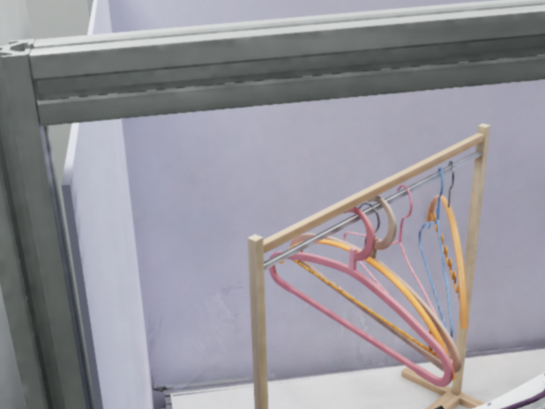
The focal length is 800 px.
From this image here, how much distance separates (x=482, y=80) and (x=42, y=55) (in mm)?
246

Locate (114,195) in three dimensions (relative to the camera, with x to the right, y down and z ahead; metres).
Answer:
(-0.189, -0.011, 0.949)

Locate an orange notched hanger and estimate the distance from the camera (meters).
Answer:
(463, 297), 1.328 meters

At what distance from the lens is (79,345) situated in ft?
1.720

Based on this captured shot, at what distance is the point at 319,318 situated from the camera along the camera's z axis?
177.8 cm

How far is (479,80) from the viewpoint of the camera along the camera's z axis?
18.62 inches

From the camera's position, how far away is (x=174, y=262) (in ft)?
5.449

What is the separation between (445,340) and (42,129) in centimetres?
91.9

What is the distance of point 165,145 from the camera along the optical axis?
155.9cm

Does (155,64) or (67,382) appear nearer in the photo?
(155,64)

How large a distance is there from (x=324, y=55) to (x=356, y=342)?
1424 millimetres

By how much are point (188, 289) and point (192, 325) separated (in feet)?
0.299

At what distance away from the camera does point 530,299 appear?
185.6 cm

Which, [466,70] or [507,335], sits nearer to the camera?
[466,70]

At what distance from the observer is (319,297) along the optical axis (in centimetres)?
175.6

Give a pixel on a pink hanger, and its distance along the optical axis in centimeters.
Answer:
(441, 382), 120.1 centimeters

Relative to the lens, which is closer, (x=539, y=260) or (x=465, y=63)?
(x=465, y=63)

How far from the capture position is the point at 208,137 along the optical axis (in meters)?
1.569

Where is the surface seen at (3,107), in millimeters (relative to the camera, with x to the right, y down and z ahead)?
(-150, -54, 441)
